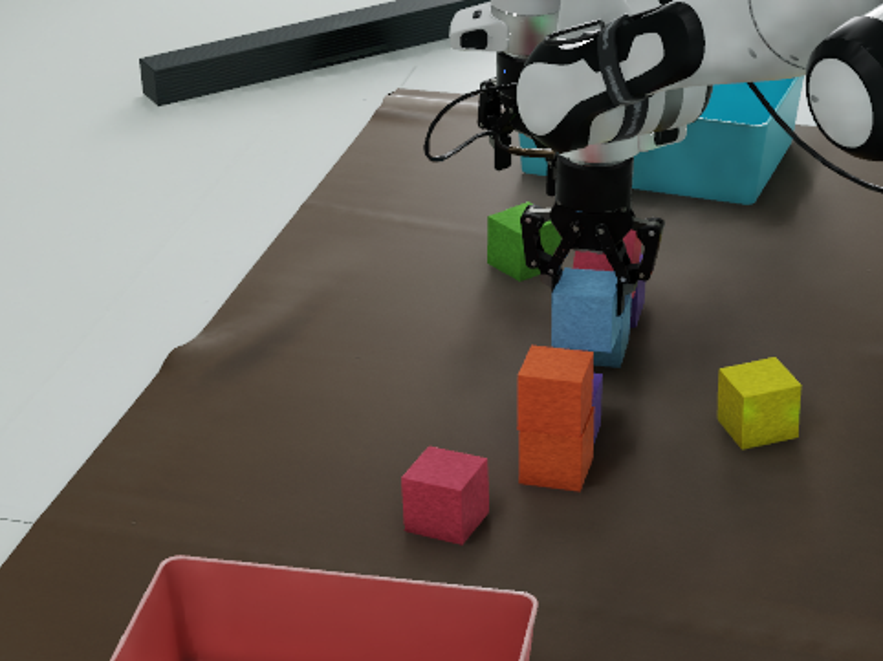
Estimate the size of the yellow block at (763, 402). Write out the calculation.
True size: about 8.8 cm
Edges: (718, 412), (800, 394)
Size in pixels = sqrt((800 - 718)^2 + (412 - 394)^2) = 84 px
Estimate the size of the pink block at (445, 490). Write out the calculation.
True size: about 8.4 cm
Edges: (435, 538), (454, 452)
Size in pixels = sqrt((454 - 435)^2 + (538 - 452)^2) = 88 px
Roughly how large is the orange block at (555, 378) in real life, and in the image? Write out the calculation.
True size: about 8.5 cm
Edges: (550, 433), (559, 348)
Size in pixels = sqrt((559 - 550)^2 + (433 - 348)^2) = 85 px
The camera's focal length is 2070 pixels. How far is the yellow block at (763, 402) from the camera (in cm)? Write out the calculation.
Depth = focal length * true size / size in pixels = 2070 * 8.8 / 84 = 216.9 cm
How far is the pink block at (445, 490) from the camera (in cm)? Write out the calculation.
Depth = focal length * true size / size in pixels = 2070 * 8.4 / 88 = 197.6 cm
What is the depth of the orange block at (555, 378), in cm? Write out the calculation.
Depth = focal length * true size / size in pixels = 2070 * 8.5 / 85 = 207.0 cm
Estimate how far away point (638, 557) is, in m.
1.922
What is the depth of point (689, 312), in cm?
231.7
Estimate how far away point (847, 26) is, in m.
1.498
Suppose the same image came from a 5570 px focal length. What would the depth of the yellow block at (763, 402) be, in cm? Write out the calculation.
Depth = focal length * true size / size in pixels = 5570 * 8.8 / 84 = 583.5 cm
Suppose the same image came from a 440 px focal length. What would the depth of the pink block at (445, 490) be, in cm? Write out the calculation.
Depth = focal length * true size / size in pixels = 440 * 8.4 / 88 = 42.0 cm
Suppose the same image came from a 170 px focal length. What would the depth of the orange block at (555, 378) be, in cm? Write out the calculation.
Depth = focal length * true size / size in pixels = 170 * 8.5 / 85 = 17.0 cm
